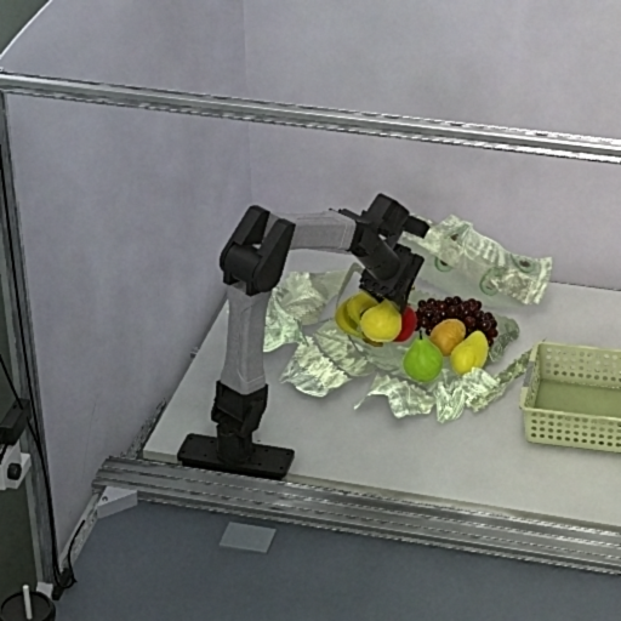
The depth of the pale green plastic bag at [478, 391] is 404cm.
The depth of the surface at [266, 109] is 305cm.
The depth of the surface at [89, 576] is 373cm.
The depth of the surface at [211, 254] is 430cm.
